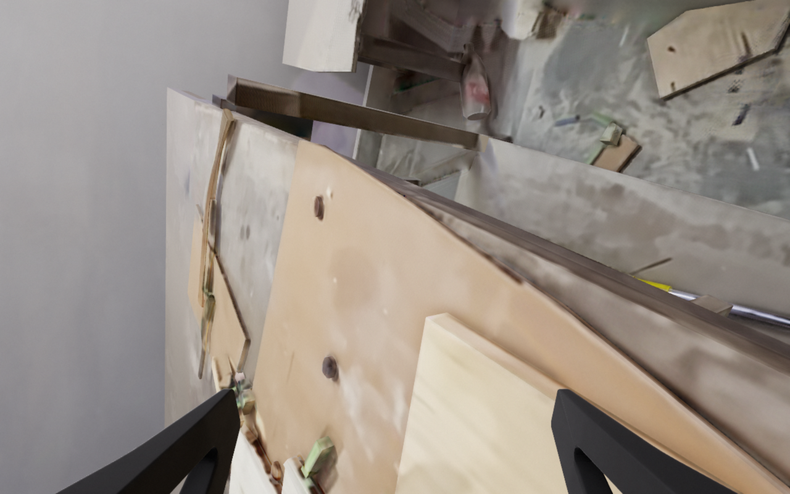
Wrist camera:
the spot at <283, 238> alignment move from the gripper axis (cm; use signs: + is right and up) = [-11.5, -8.0]
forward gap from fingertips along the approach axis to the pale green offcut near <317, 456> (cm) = 17.0
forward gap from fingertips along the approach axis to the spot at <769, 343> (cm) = 4.4
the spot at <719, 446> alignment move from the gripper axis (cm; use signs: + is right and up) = [11.2, -3.3]
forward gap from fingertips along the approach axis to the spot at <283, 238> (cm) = 30.7
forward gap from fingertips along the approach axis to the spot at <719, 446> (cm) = 1.4
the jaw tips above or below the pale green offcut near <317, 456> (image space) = above
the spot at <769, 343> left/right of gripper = right
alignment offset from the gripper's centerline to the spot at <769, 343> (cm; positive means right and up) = [14.6, -1.2]
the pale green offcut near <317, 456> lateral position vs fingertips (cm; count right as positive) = -6.9
